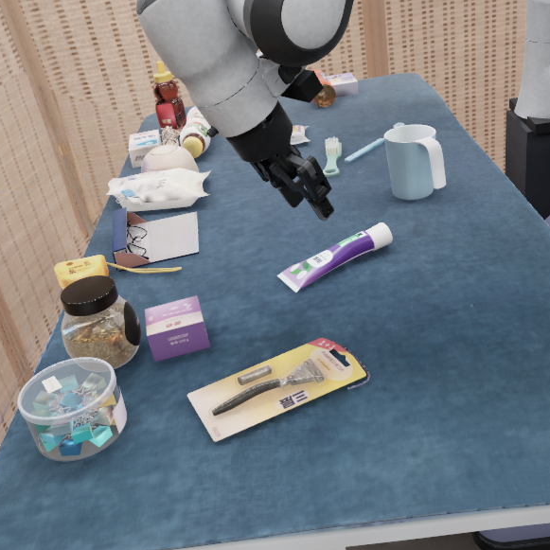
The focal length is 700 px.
distance the surface at (198, 36) and the green brush at (330, 143)
(in metres) Leave out the unit. Answer: 0.68
distance the yellow razor pack at (322, 374) and the purple toothpaste tube at (303, 269)
(in metres) Leave out the unit. Answer: 0.23
distance the surface at (77, 142) and the surface at (540, 29)
(in metres) Leave out the unit. Answer: 1.38
distance the surface at (47, 18) and the surface at (16, 59)
(in metres) Leave out the unit. Answer: 0.14
distance the surface at (115, 142) and the surface at (548, 164)
(in metres) Leave out the unit. Answer: 1.29
What's the distance to the yellow razor pack at (322, 374) from the camera position, in metres? Leave out the unit. Answer: 0.75
Where along the depth axis is the green brush at (330, 143), counting from the camera, in metres? Leave out the unit. Answer: 1.35
Does the surface at (198, 36) appear deeper in the image than the purple toothpaste tube at (303, 269)? Reply YES or NO. Answer: NO
